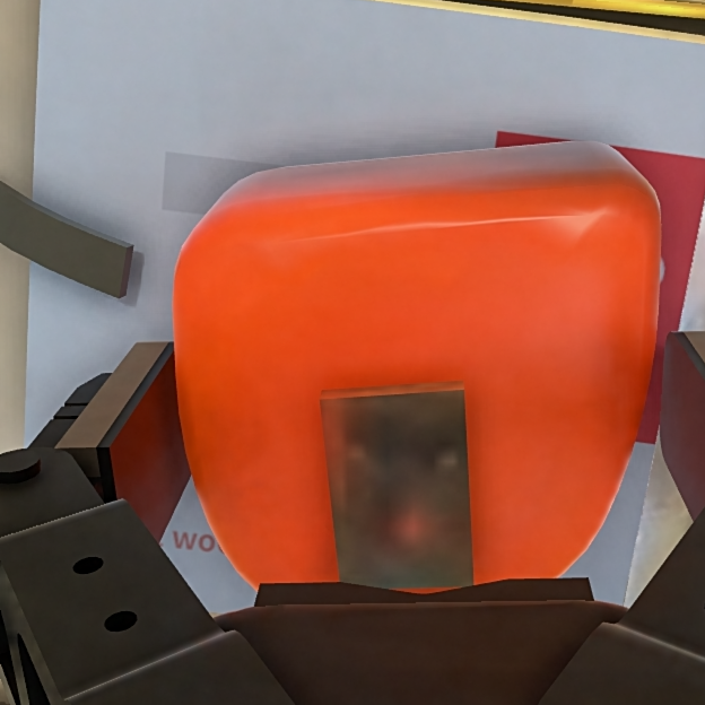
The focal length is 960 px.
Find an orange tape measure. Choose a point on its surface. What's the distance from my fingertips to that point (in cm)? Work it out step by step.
Where the fingertips would meet: pixel (427, 385), depth ≈ 15.5 cm
Orange tape measure: pixel (395, 357), depth ≈ 13.1 cm
Ahead = object depth − fingertip depth = 13.1 − 15.5 = -2.4 cm
Right of the fingertips ≈ -0.4 cm
Down from the fingertips ≈ -0.6 cm
Total distance = √(ahead² + right² + down²) = √((-2.4)² + (-0.4)² + (-0.6)²) = 2.5 cm
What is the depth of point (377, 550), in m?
0.137
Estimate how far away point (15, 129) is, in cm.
18.8
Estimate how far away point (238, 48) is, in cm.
15.4
